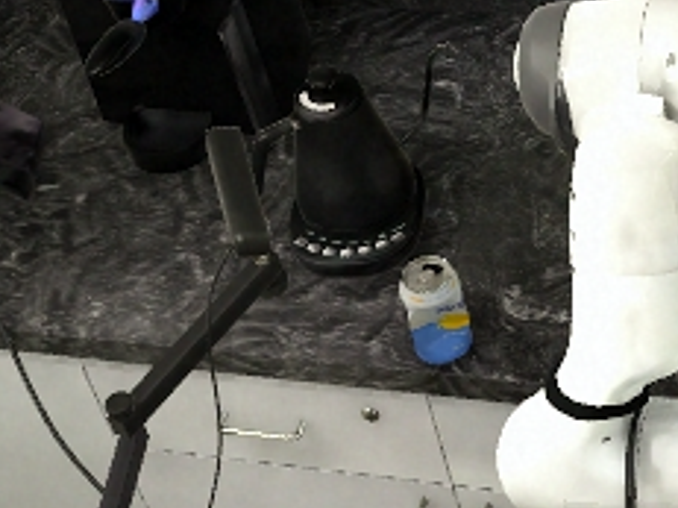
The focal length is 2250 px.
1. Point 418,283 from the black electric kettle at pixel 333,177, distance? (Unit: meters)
approx. 0.21 m
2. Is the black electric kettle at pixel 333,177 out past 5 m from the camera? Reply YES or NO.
NO
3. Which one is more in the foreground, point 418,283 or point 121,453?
point 121,453
